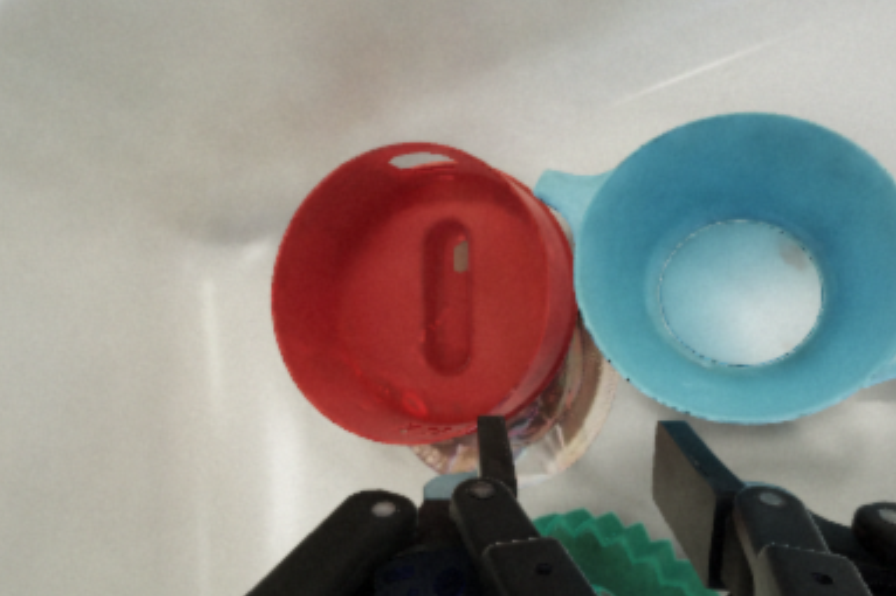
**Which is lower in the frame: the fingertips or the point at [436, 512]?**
the point at [436, 512]

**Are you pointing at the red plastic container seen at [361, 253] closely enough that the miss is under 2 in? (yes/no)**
no

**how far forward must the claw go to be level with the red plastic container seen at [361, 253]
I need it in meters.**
0.154 m

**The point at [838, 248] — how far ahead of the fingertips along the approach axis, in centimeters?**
7.0 cm

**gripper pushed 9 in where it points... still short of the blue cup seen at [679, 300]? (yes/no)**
no

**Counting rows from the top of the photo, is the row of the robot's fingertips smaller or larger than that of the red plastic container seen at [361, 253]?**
larger

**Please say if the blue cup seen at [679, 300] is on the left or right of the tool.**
right

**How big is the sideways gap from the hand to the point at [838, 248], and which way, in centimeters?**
right 10.4 cm

